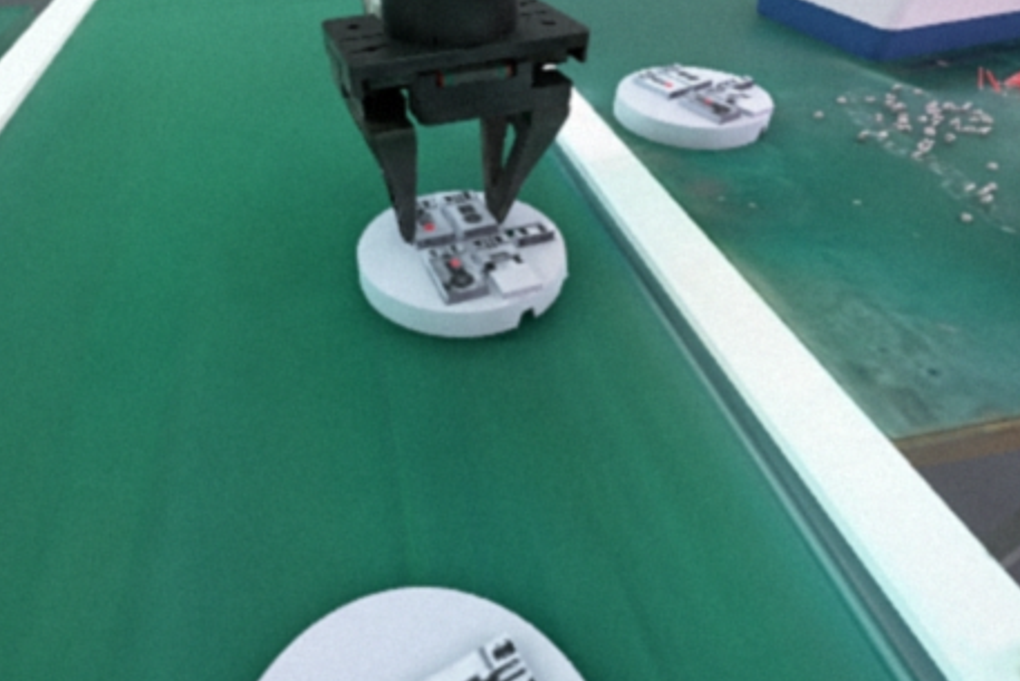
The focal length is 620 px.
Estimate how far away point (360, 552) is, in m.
0.217
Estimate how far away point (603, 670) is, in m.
0.187
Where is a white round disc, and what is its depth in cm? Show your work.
Pixel: (456, 289)
Edges: (359, 271), (566, 257)
Apparent size = √((566 − 359)² + (271 − 257)²) = 207 px
Actual size ≈ 10.2 cm
Depth = focal length × actual size ÷ apparent size = 620 × 10.2 ÷ 207 = 30.6 cm
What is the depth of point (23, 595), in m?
0.208
